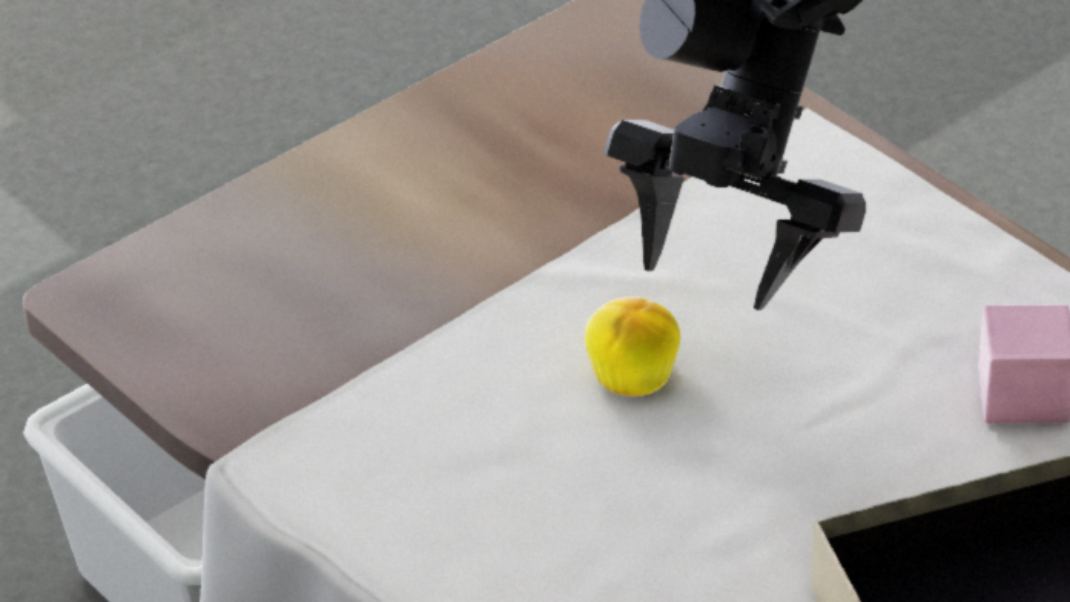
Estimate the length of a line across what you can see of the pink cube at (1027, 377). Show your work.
Real size: about 8.5 cm
Endpoints: (1027, 305), (1027, 423)
Size in pixels = 423 - 305 = 118 px
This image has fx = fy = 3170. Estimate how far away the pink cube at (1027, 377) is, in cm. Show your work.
Distance = focal length * real size / size in pixels = 3170 * 8.5 / 118 = 228.3 cm
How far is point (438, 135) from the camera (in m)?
2.533
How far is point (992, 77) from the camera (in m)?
3.852
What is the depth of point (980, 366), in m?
2.321
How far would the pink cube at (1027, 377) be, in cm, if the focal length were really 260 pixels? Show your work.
Distance = focal length * real size / size in pixels = 260 * 8.5 / 118 = 18.7 cm
